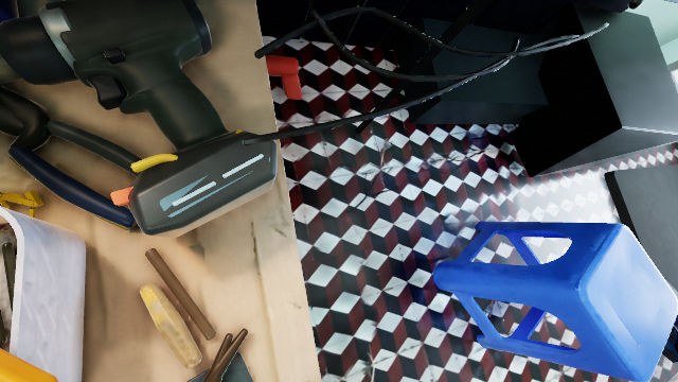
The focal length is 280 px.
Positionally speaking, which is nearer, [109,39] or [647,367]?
[109,39]

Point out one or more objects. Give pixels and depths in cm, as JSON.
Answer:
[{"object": "pliers", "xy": [25, 118], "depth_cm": 22.3}, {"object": "blue plastic stool", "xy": [612, 311], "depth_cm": 63.0}]

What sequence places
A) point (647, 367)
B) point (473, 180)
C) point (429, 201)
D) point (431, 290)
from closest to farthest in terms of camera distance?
point (647, 367) → point (431, 290) → point (429, 201) → point (473, 180)

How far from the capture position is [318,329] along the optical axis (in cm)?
83.0

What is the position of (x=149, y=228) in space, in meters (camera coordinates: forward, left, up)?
(0.189, 0.126, -0.025)

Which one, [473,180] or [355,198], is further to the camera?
[473,180]

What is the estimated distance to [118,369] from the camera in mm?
220

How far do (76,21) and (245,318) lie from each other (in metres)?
0.27

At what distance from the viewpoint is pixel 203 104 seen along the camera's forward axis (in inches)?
9.50

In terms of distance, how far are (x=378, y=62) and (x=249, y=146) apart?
103.8 centimetres

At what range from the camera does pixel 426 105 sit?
39.69 inches

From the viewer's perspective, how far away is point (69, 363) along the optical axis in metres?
0.20

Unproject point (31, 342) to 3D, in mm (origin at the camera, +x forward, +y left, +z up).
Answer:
(157, 171, -84)

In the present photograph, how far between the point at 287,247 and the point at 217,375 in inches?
4.55

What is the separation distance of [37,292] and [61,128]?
0.449 feet

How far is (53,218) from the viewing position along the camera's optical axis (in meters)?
0.23

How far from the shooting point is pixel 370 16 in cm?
95.3

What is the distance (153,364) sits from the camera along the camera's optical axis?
0.746 feet
